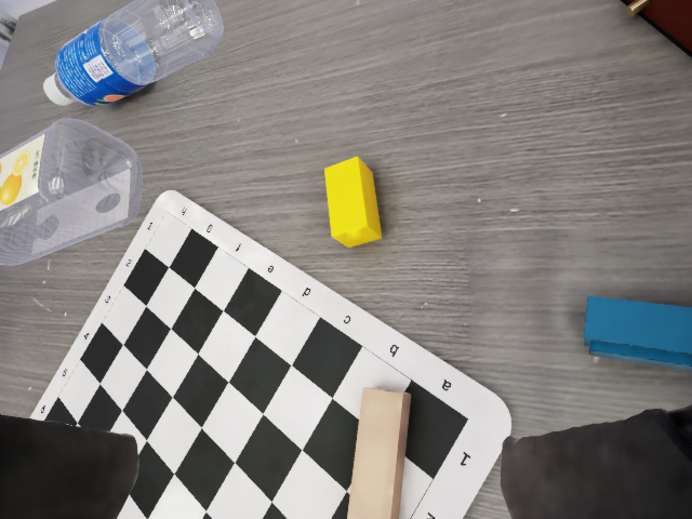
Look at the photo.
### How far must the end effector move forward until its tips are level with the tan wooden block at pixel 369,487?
approximately 10.9 cm

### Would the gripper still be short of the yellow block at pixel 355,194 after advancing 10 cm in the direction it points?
yes

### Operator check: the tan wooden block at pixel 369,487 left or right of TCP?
right

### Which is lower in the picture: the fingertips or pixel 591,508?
pixel 591,508

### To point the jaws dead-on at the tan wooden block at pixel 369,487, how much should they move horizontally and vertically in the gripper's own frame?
right by 2.0 cm; down by 11.6 cm

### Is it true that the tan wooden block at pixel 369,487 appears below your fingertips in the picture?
yes

